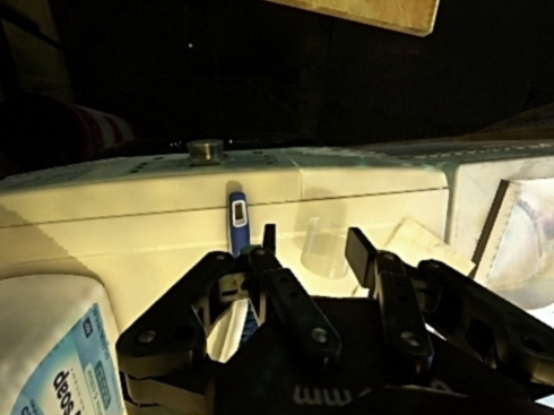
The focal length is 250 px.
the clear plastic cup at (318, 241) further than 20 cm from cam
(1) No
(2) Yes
2
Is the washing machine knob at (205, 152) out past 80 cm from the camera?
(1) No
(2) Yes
1
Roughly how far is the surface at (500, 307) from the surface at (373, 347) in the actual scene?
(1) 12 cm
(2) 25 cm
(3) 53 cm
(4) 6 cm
4
